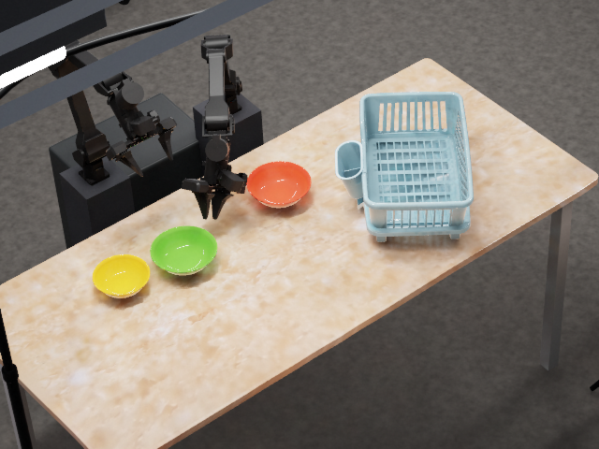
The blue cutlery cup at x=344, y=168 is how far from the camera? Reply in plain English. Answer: Roughly 4.60 m from the viewpoint.
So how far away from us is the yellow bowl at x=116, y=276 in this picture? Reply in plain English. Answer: I'd estimate 4.45 m.
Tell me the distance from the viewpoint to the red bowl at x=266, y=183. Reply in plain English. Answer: Approximately 4.68 m.
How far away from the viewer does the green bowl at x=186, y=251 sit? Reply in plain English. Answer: Roughly 4.51 m from the viewpoint.
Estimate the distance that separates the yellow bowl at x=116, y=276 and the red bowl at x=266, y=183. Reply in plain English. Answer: Somewhere around 0.50 m.
